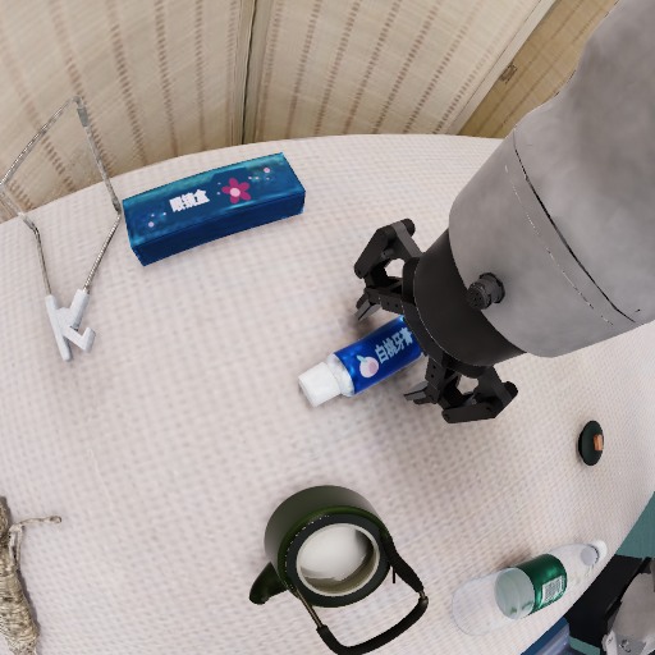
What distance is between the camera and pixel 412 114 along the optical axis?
0.534m

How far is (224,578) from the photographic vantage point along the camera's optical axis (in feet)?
0.683

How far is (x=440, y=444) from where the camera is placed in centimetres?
28.4

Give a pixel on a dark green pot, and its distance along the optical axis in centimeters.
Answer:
[326,544], 23.4 centimeters

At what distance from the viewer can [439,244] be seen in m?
0.143

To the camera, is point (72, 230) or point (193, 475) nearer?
point (193, 475)

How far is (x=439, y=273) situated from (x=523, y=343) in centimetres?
4.9

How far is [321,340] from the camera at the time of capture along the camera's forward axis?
11.37 inches

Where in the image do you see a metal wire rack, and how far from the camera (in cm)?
(65, 329), 22.7 cm

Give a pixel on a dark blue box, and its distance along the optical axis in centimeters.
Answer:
(173,230), 24.9 centimeters

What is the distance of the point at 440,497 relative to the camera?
0.269 meters

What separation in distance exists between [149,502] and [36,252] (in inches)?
10.90

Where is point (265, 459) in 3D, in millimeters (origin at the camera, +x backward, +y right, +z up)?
(-248, -50, -107)

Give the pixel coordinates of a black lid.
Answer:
[592,456]

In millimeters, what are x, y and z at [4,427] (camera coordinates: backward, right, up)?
(-193, -305, -95)

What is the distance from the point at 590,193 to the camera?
2.35 inches

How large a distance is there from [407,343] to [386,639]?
0.237m

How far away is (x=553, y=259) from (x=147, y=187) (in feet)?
1.188

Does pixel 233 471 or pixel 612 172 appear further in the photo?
pixel 233 471

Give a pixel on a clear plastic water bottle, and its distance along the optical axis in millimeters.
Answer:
(516, 583), 206 millimeters

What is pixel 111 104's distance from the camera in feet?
0.971
